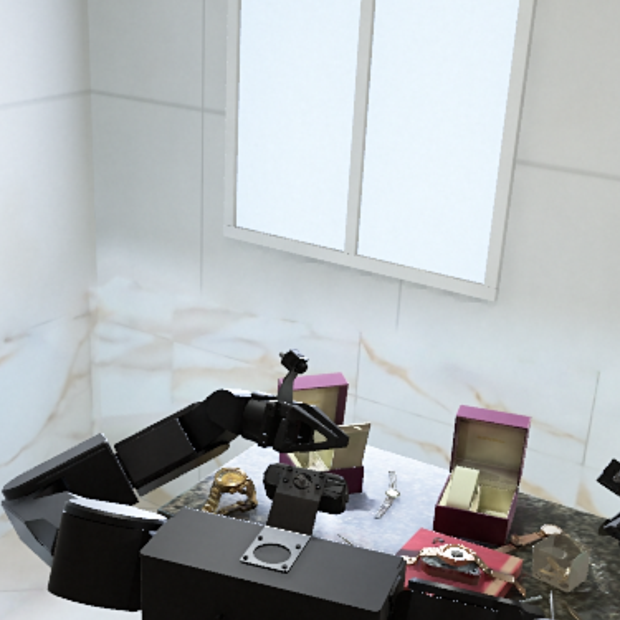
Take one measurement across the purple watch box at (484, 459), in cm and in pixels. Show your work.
Real size ≈ 20.5 cm
Edge pixels: (469, 538), (494, 410)
Apparent size = √((494 − 469)² + (538 − 410)²) = 130 px
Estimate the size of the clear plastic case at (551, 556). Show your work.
Real size ≈ 8.7 cm
Edge pixels: (532, 548), (586, 573)
Apparent size = √((586 − 532)² + (573 − 548)²) = 60 px
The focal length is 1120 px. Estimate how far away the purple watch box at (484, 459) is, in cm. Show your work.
Depth = focal length × real size / apparent size = 1120 × 20.5 / 130 = 176.6 cm
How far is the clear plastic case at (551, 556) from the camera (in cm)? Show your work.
Depth = focal length × real size / apparent size = 1120 × 8.7 / 60 = 162.4 cm
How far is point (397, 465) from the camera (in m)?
1.917
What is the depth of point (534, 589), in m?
1.586
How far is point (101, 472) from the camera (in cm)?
157.5
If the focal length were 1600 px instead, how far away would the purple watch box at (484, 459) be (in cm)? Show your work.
Depth = focal length × real size / apparent size = 1600 × 20.5 / 130 = 252.3 cm
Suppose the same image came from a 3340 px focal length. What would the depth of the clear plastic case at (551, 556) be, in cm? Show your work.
Depth = focal length × real size / apparent size = 3340 × 8.7 / 60 = 484.3 cm
